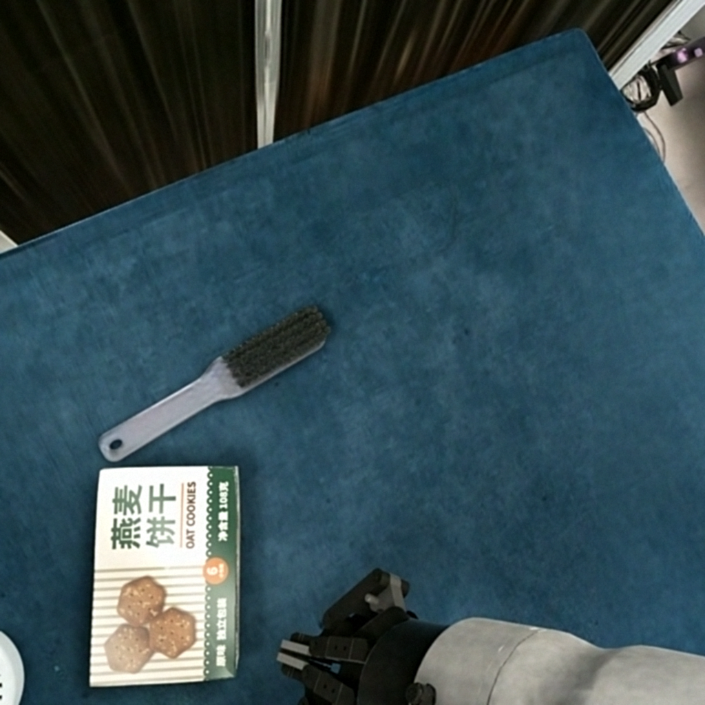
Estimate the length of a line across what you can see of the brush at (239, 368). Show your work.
True span ≈ 20.9 cm
Edge pixels: (101, 451), (323, 319)
Span in the image = sqrt((323 - 101)^2 + (451 - 319)^2) = 258 px
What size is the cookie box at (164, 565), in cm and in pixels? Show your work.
True span ≈ 15.0 cm
Edge pixels: (164, 682), (165, 466)
Span in the image = sqrt((165 - 164)^2 + (682 - 466)^2) = 216 px
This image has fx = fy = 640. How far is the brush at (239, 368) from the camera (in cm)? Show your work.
Depth = focal length * true span / span in the image = 640 * 20.9 / 258 = 51.8 cm
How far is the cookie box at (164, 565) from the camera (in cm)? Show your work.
Depth = focal length * true span / span in the image = 640 * 15.0 / 216 = 44.4 cm
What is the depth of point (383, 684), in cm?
31.8
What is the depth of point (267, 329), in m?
0.516
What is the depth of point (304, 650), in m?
0.421
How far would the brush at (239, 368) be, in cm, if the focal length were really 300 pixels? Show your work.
Depth = focal length * true span / span in the image = 300 * 20.9 / 258 = 24.3 cm
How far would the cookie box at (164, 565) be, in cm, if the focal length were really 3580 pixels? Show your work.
Depth = focal length * true span / span in the image = 3580 * 15.0 / 216 = 248.6 cm
